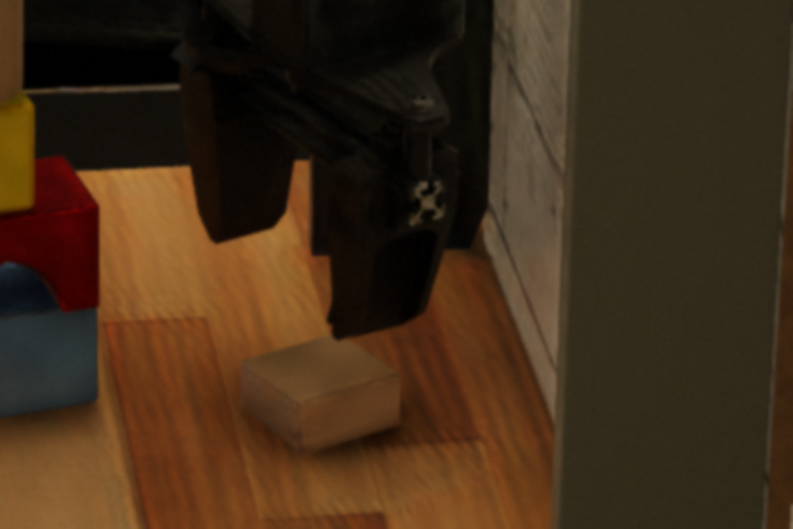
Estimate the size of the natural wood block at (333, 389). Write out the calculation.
True size ≈ 3.9 cm
Endpoints: (248, 414), (396, 371)
Size in the image = √((396 − 248)² + (414 − 371)²) = 154 px
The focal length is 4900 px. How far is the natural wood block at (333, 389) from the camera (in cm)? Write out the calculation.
Depth = focal length × true size / size in the image = 4900 × 3.9 / 154 = 124.1 cm
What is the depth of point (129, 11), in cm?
146.4
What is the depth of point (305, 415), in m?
1.207
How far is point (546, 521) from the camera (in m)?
1.185
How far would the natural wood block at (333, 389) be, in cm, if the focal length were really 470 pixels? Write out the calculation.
Depth = focal length × true size / size in the image = 470 × 3.9 / 154 = 11.9 cm
